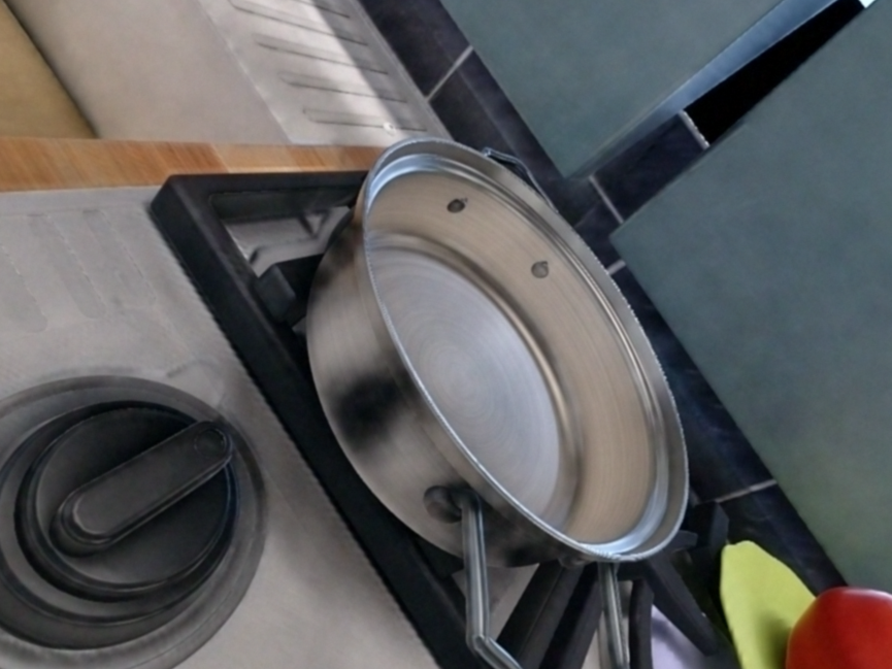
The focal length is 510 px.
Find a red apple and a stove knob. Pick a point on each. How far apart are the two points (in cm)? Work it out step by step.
Red apple: at (844, 648), depth ≈ 14.3 cm
Stove knob: at (134, 536), depth ≈ 7.1 cm
Offset across the image ≈ 16.4 cm
Depth offset = 14.3 − 7.1 = 7.2 cm
Total distance = √(offset across the image² + depth offset²) = √(16.4² + 7.2²) = 17.9 cm
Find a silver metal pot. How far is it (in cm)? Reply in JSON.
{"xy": [495, 363], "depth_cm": 14.4}
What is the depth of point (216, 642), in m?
0.084
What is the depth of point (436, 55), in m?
0.268
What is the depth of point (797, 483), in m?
0.211
